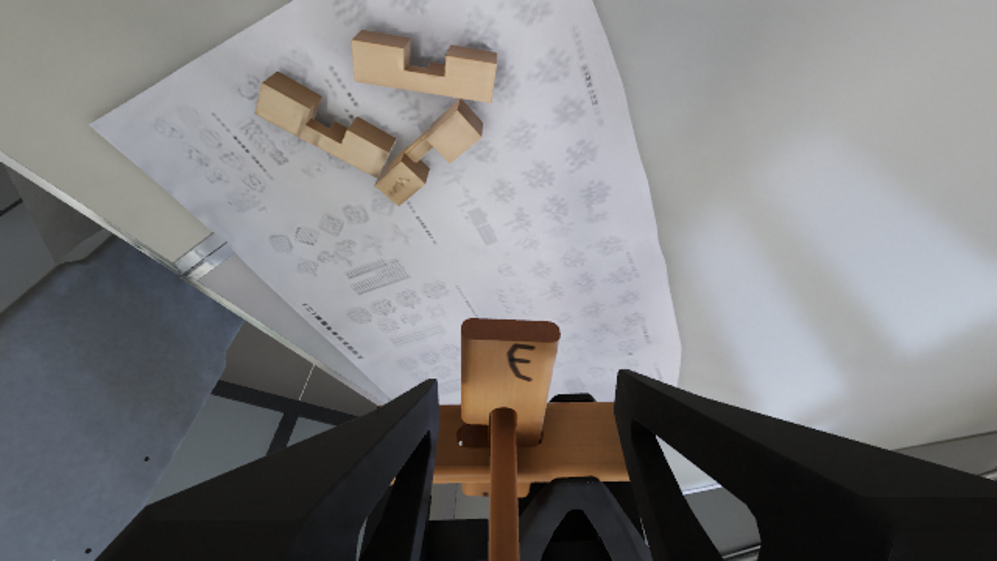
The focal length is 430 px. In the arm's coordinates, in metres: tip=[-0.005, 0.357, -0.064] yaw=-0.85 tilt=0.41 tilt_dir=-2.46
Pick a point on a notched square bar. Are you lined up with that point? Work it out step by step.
Notched square bar: pixel (285, 112)
Spot straight below the gripper: (525, 372)
Gap right in the image ≈ -0.123 m
Gap up in the image ≈ 0.015 m
Image right, in the arm's axes = (cos(yaw), sin(yaw)) = (cos(-0.85), sin(-0.85)) = (0.660, -0.751)
Image up, in the arm's axes = (-sin(yaw), cos(yaw)) = (0.751, 0.660)
Move = gap right × image right + gap up × image up = -0.123 × (0.660, -0.751) + 0.015 × (0.751, 0.660) = (-0.070, 0.102) m
New position = tip + move = (-0.005, 0.357) + (-0.070, 0.102) = (-0.075, 0.459) m
Distance to move = √((-0.070)² + 0.102²) = 0.124 m
Lined up (within 0.02 m)? 0.124 ≥ 0.02, so no
